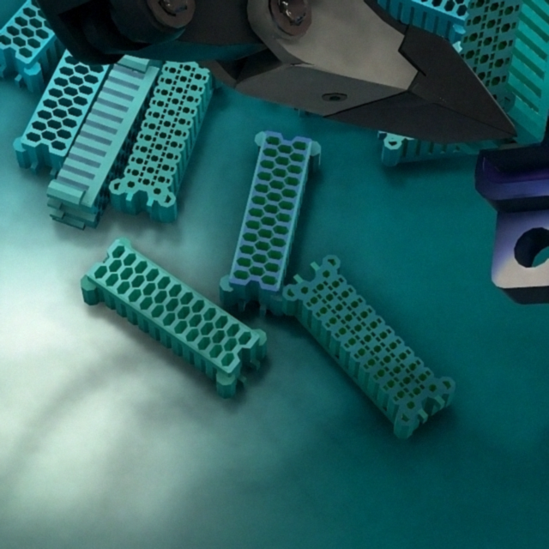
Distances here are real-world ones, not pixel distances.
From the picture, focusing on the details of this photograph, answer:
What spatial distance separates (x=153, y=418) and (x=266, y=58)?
18.6 centimetres

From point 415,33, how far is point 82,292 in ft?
0.62

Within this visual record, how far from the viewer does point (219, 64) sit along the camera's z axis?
27.4 centimetres

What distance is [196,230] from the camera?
0.47m

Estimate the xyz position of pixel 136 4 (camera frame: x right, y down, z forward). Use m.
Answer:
(-0.020, -0.039, 0.243)

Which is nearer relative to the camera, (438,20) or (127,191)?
(127,191)

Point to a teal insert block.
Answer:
[340, 313]

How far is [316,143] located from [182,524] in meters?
0.11

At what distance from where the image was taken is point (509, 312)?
0.46m

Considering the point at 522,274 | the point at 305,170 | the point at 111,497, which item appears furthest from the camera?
the point at 305,170

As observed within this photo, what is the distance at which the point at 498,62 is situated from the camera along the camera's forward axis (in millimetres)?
306

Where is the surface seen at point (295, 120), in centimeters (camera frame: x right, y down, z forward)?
(0.6, -4.4, 48.1)

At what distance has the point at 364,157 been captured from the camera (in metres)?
0.48

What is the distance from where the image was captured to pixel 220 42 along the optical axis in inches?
10.17

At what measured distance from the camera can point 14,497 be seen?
0.43 metres

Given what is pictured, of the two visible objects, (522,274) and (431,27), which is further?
(431,27)

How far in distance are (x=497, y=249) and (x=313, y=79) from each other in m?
0.07

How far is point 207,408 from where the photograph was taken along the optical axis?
442mm
